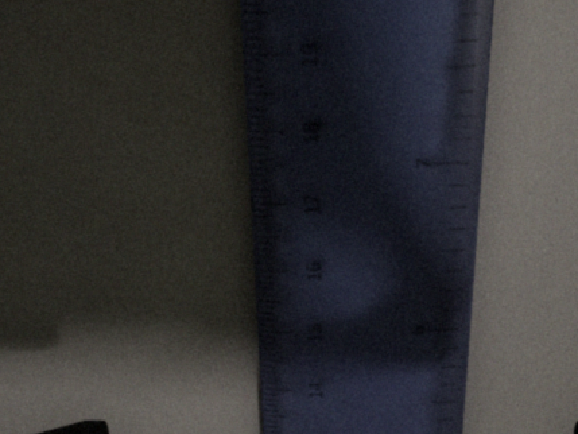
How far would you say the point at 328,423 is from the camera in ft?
0.418

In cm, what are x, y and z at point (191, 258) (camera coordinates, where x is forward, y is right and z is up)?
(11.9, -1.4, -0.6)

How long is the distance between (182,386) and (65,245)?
2.8 cm

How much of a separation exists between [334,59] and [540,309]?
0.048 m

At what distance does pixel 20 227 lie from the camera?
0.118m

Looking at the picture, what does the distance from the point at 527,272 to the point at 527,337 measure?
11 mm

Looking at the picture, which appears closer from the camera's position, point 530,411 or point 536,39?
point 536,39

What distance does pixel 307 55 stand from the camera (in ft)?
0.335

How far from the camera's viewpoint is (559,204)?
112mm

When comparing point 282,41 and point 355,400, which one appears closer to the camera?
point 282,41

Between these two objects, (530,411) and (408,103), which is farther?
(530,411)

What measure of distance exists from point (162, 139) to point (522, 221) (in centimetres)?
5.0

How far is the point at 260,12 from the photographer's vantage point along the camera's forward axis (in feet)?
0.329

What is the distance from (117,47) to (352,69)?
30 millimetres

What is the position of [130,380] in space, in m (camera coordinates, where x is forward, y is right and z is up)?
(0.129, -0.024, -0.025)

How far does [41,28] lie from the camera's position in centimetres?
10.5

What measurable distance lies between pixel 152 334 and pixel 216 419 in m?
0.018

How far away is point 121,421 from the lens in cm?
13.2

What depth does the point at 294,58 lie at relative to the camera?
0.102 meters

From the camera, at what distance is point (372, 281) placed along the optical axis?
0.116 metres

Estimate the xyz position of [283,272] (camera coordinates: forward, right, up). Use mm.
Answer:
(116, -1, -8)
